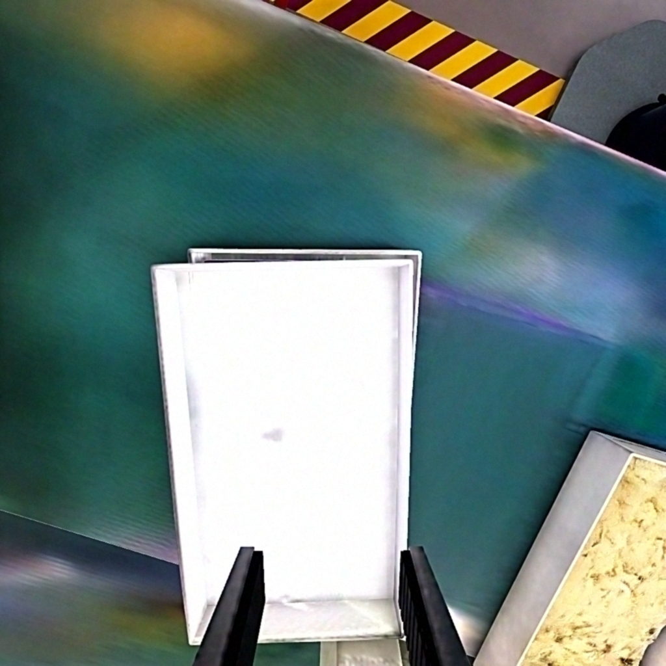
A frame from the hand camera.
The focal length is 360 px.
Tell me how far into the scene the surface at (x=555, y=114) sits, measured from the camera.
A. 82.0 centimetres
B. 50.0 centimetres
A.
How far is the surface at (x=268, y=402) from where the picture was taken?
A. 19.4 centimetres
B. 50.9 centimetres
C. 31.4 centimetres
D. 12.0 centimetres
A.
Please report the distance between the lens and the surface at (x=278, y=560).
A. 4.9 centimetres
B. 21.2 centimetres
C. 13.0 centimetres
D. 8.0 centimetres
B.
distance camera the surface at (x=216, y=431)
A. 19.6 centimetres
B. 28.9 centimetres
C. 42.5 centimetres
A.
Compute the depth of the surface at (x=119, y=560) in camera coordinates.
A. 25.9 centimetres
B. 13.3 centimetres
A.
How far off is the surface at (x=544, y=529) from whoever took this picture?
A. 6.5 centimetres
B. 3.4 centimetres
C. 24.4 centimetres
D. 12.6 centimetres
C.
